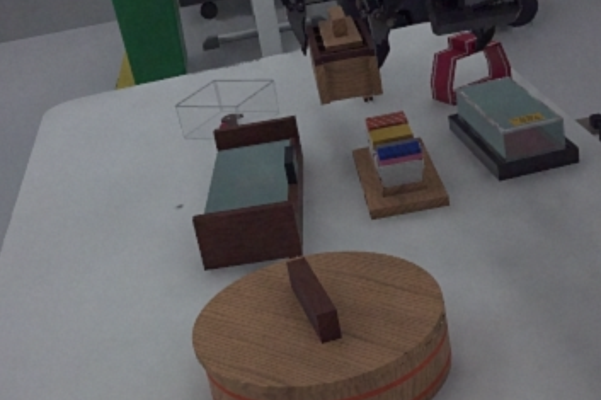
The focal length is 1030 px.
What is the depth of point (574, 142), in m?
1.010
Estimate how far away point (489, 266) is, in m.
0.822
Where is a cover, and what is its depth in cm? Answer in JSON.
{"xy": [486, 114], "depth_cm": 99.4}
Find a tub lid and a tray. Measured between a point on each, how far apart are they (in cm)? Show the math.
Tub lid: at (322, 331), depth ≈ 67.6 cm
Tray: at (458, 126), depth ≈ 106.2 cm
Offset across the image ≈ 22.8 cm
Depth offset = 106.2 − 67.6 = 38.6 cm
Total distance = √(offset across the image² + depth offset²) = √(22.8² + 38.6²) = 44.8 cm
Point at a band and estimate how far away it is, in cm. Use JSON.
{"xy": [448, 57], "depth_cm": 115.9}
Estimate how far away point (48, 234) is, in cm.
105.8
